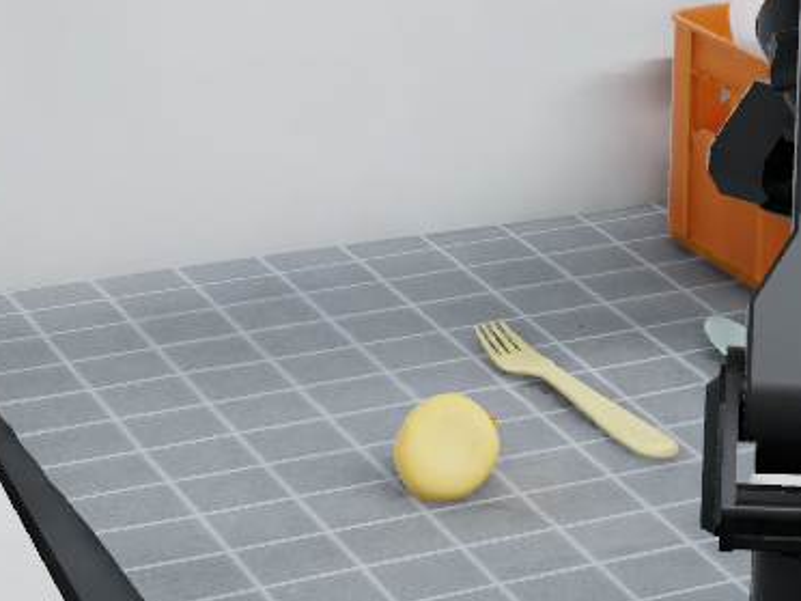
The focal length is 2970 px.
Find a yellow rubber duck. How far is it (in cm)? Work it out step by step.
Location: (425, 453)
Edge pixels: (407, 487), (484, 410)
Apparent size = √((484 - 407)² + (487 - 410)²) = 109 px
True size ≈ 5.0 cm
Distance = focal length · true size / apparent size = 2970 · 5.0 / 109 = 136.2 cm
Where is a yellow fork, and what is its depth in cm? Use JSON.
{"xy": [653, 449], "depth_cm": 139.6}
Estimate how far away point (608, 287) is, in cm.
159.6
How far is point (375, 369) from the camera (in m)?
1.487
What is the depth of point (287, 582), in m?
1.273
